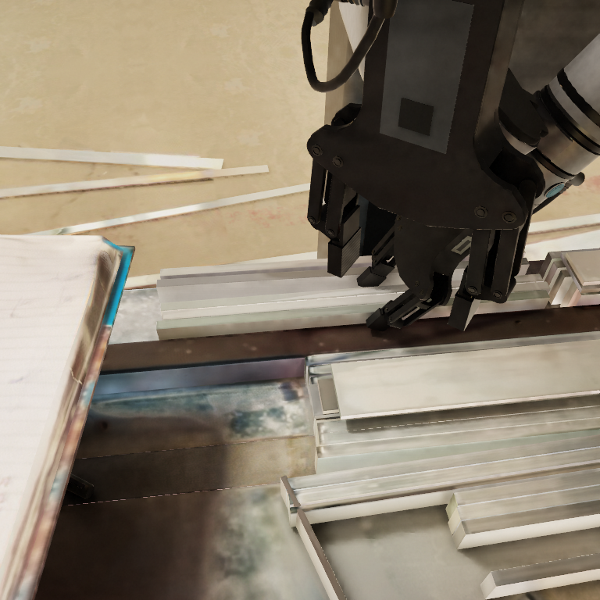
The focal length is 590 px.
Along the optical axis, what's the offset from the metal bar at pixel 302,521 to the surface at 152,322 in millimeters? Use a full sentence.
Taking the metal bar at pixel 302,521 as the reference, the surface at 152,322 is farther away by 151 millimeters.

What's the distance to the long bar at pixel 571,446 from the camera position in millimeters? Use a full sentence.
Relative to the camera, the long bar at pixel 571,446 sits at a depth of 442 millimeters.

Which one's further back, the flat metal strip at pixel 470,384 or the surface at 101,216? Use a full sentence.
In this photo, of the flat metal strip at pixel 470,384 and the surface at 101,216, the more distant one is the surface at 101,216.

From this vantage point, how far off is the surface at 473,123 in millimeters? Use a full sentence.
The surface at 473,123 appears at a camera distance of 194 millimeters.

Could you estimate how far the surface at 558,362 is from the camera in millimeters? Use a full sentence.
Relative to the camera, the surface at 558,362 sits at a depth of 474 millimeters.

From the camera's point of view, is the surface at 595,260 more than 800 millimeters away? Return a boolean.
False

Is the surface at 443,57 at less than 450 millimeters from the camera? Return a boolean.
True

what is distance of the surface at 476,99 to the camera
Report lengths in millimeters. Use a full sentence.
The surface at 476,99 appears at a camera distance of 188 millimeters.

